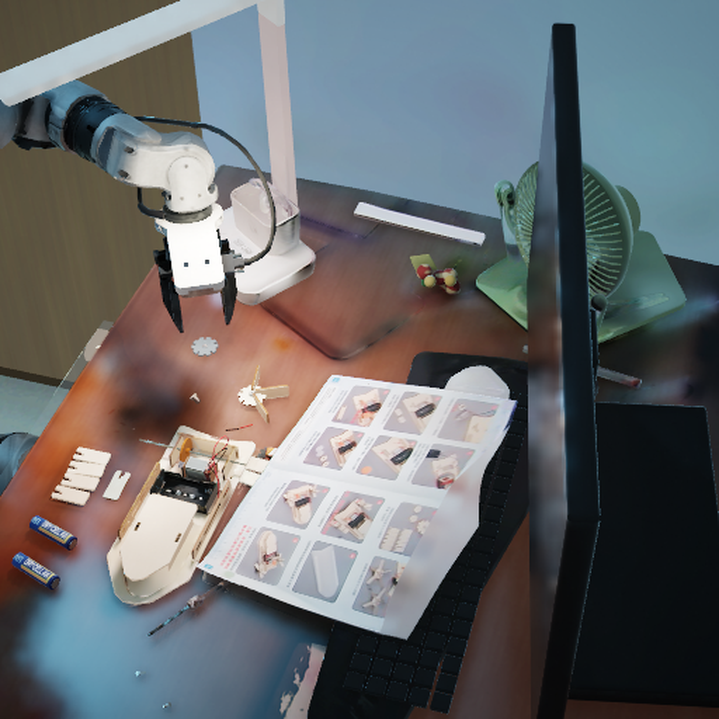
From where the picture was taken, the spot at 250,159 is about 4 ft away.
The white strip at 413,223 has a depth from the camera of 6 ft.
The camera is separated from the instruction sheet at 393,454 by 5 ft.
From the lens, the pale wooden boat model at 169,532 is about 4 ft away.
